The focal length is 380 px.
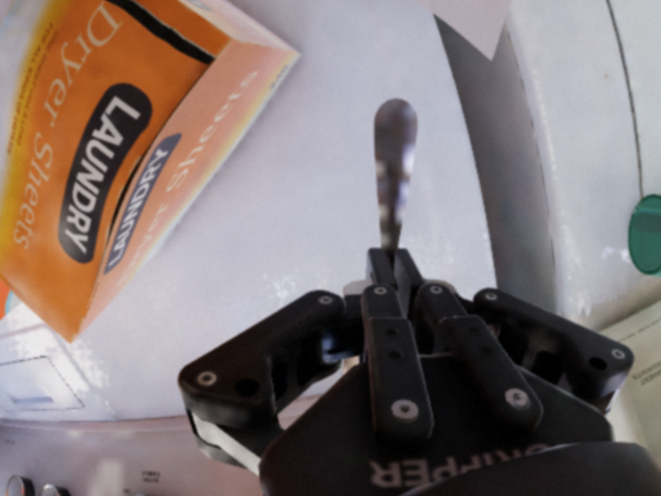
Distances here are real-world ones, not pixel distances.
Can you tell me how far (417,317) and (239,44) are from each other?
0.363 ft

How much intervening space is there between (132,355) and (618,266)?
462 mm

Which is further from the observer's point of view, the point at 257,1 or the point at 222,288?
the point at 222,288

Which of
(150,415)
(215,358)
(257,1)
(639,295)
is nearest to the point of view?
(215,358)

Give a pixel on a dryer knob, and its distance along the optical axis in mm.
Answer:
(17, 488), 311 mm

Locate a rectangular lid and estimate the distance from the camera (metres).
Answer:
[22,393], 0.382 metres

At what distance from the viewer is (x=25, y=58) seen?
0.101m

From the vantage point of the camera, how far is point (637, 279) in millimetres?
281

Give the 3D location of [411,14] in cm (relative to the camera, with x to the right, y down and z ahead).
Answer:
(5.2, -14.8, 20.8)

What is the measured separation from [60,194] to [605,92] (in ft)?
1.147

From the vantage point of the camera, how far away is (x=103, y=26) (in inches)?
3.78

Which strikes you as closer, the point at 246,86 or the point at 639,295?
the point at 246,86

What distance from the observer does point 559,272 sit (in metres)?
0.297

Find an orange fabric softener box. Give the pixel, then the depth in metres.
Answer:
(99, 56), 0.101 metres

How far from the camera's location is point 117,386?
35.1cm

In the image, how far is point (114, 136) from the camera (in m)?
0.118

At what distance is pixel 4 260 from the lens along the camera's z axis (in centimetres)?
14.3

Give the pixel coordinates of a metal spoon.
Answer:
(398, 127)

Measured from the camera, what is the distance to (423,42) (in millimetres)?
215

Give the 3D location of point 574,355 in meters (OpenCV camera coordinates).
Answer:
(0.069, 0.031, 0.090)

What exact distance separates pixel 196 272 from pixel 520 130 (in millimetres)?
290
